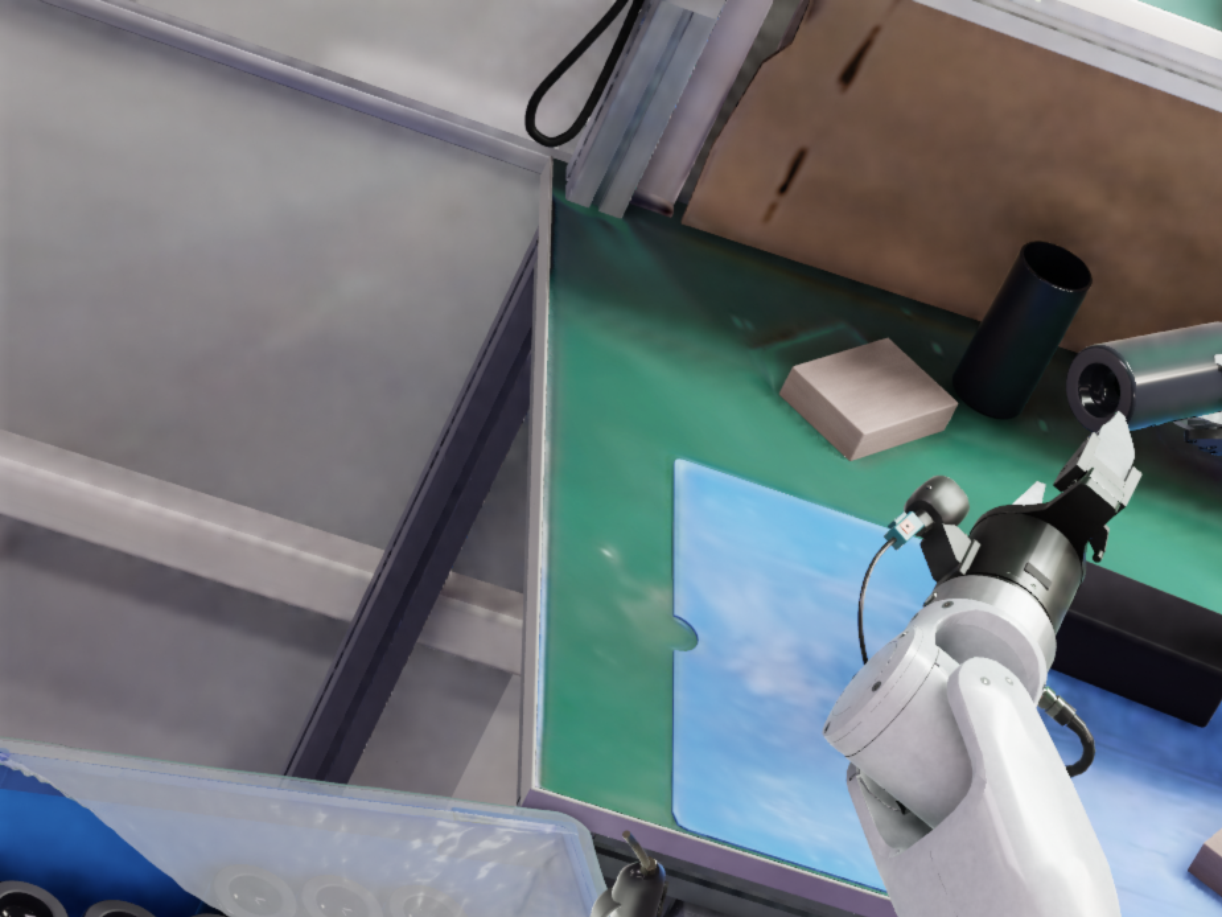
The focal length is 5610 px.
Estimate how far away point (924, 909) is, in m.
2.938
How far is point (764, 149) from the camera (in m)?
3.685
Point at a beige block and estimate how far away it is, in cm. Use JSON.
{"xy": [872, 381], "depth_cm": 362.3}
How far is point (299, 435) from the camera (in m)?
3.883
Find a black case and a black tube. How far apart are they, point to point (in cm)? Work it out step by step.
Black case: pixel (1122, 630), depth ≈ 348.3 cm
Black tube: pixel (1009, 334), depth ≈ 365.5 cm
Offset in the image plane ≈ 21.0 cm
Depth offset = 365.5 - 348.3 = 17.2 cm
Distance = √(offset in the image plane² + depth offset²) = √(21.0² + 17.2²) = 27.1 cm
